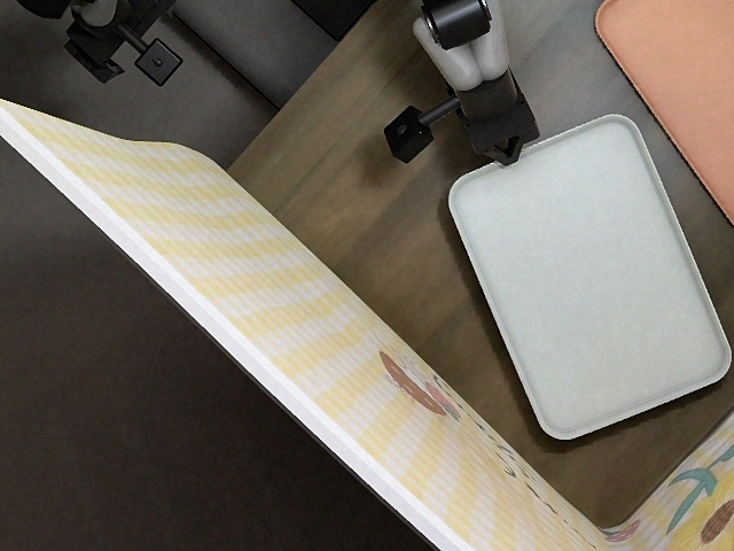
From where this photo was taken, how far away is the white tray seen at (618,321) (m)?
Answer: ~1.36 m
Is the distance from the camera to the spot at pixel (533,220) smaller than the distance from the camera to the spot at pixel (276,445)? True or false?
Answer: true
Depth reading at the spot at pixel (630,328) (m)?
Answer: ~1.36 m
The spot at pixel (570,403) or the spot at pixel (239,501): which one is farther away from the camera?
Answer: the spot at pixel (239,501)
Taking depth into account, what's the distance between the white tray seen at (618,321) and the spot at pixel (570,403) (m)?
Answer: ~0.10 m
I'd like the distance from the camera to the spot at pixel (249,103). Give it in m.
Answer: ~2.20 m
How far away from the viewer does the spot at pixel (195,362) sit (m)?
Answer: ~2.21 m
